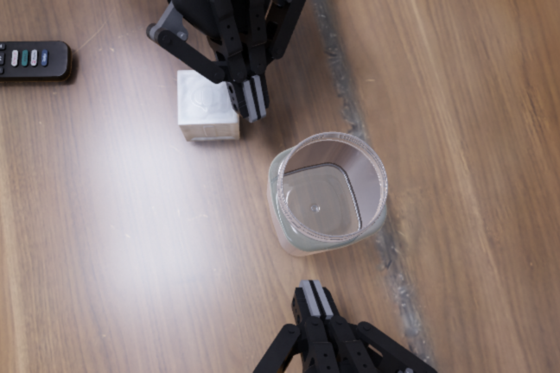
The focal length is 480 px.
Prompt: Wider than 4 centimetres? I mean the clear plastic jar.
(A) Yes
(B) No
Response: (A) Yes

